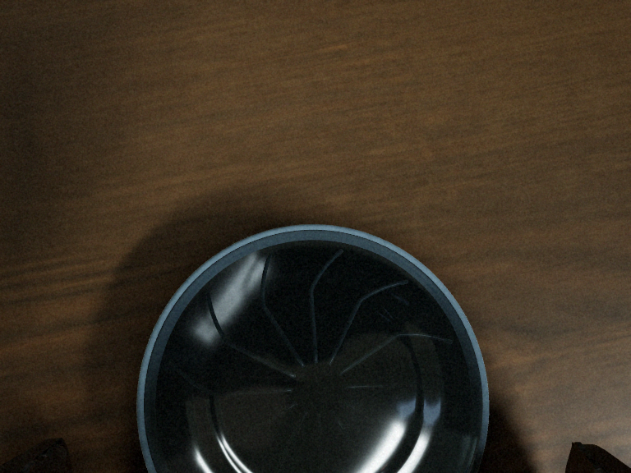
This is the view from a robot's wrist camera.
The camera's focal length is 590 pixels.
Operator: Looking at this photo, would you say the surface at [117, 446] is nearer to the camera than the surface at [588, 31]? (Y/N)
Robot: Y
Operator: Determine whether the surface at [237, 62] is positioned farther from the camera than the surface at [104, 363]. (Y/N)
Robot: Y
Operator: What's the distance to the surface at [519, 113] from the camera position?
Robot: 130 millimetres
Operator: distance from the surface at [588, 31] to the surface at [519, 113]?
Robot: 29 millimetres
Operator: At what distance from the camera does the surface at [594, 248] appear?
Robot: 121 millimetres
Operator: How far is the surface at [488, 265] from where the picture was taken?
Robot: 119 millimetres
